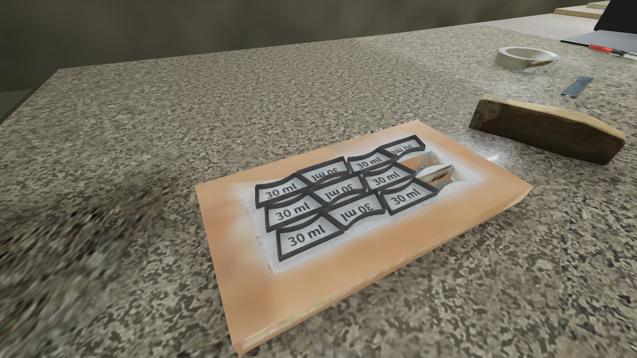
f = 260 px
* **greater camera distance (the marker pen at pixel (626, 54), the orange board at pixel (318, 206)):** The marker pen.
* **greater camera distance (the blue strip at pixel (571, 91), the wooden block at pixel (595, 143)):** The blue strip.
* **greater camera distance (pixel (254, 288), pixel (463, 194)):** Pixel (463, 194).
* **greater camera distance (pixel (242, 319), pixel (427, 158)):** Pixel (427, 158).
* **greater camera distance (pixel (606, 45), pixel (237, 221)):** Pixel (606, 45).
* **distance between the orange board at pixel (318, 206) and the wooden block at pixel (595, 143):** 297 mm.
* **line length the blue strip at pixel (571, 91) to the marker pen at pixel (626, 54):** 326 mm.
